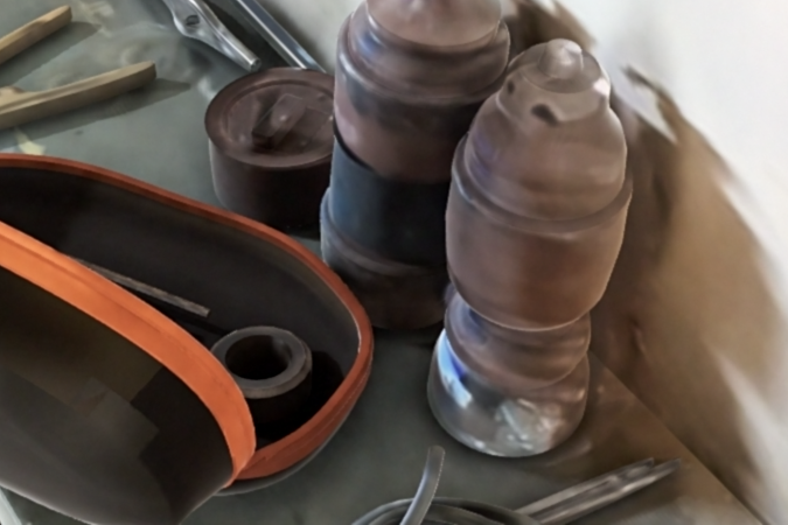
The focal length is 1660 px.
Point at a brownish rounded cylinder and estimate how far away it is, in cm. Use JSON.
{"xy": [529, 153], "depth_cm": 43.9}
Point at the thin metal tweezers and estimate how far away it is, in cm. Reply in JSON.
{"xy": [559, 505], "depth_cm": 48.4}
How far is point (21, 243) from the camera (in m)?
0.407
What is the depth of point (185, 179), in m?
0.596
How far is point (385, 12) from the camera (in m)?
0.477
